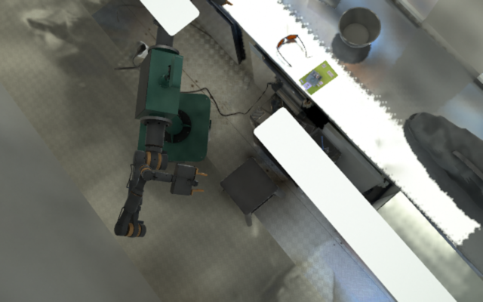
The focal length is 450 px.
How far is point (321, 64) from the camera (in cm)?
251.1
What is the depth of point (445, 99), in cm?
243.5
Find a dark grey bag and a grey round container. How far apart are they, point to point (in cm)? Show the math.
Dark grey bag: at (449, 146), depth ≈ 221.7 cm
Grey round container: at (361, 23), depth ≈ 253.7 cm
Gap across the image ≈ 77.7 cm
Depth gap = 253.7 − 221.7 = 32.0 cm
Total distance = √(gap across the image² + depth gap²) = √(77.7² + 32.0²) = 84.0 cm
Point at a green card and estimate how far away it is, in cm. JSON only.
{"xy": [326, 73], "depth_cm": 249.7}
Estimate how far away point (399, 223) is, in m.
2.309
